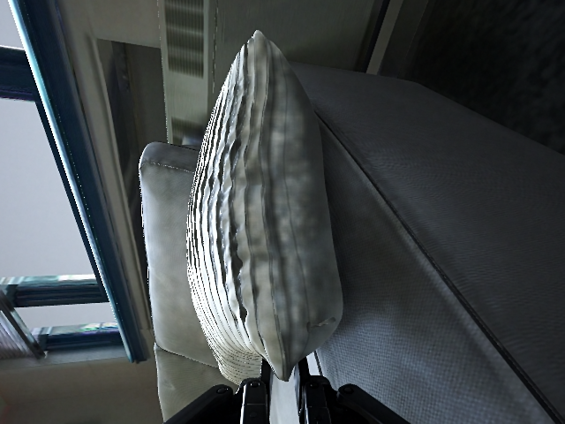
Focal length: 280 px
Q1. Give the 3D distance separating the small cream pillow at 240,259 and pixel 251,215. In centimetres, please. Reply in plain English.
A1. Looks like 3.4 cm.

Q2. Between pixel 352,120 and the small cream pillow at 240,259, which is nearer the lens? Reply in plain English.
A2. The small cream pillow at 240,259 is the nearer one.

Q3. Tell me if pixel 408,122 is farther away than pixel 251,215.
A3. yes

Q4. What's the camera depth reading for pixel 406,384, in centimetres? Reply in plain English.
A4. I'd estimate 19.4 cm.

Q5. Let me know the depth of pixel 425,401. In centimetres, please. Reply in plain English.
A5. I'd say 17.8 cm.

